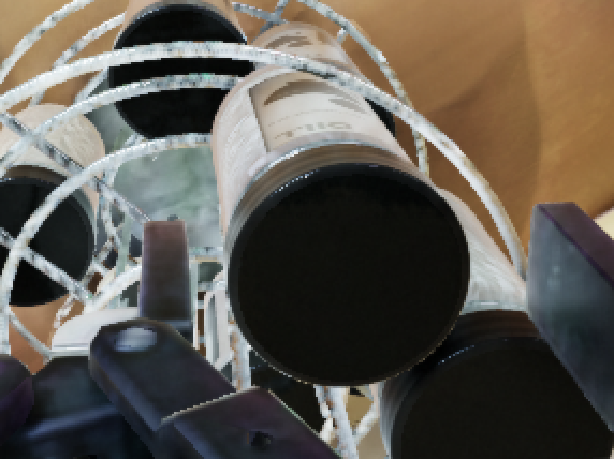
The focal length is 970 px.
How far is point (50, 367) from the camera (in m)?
0.123
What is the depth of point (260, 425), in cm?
9.5
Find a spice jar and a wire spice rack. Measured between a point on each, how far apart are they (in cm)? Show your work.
Spice jar: at (297, 206), depth ≈ 17.0 cm
Wire spice rack: at (170, 187), depth ≈ 40.4 cm
Offset in the image plane ≈ 4.0 cm
Depth offset = 40.4 - 17.0 = 23.4 cm
Total distance = sqrt(offset in the image plane^2 + depth offset^2) = sqrt(4.0^2 + 23.4^2) = 23.7 cm
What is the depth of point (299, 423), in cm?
9.5
